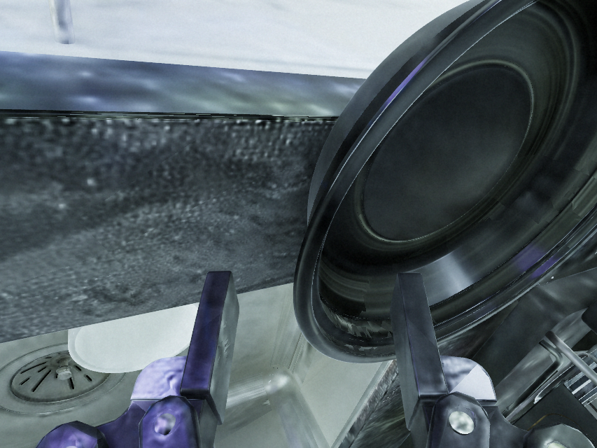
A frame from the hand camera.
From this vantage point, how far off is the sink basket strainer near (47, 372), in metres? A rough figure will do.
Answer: Somewhere near 0.41 metres.
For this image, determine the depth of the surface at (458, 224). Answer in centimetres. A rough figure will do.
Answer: Looks like 22 centimetres.
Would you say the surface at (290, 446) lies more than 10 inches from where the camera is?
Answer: yes
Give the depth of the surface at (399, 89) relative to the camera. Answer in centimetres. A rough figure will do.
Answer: Maybe 9 centimetres.
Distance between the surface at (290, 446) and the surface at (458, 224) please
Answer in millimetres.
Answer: Approximately 415 millimetres.
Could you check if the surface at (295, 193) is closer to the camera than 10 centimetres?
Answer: no
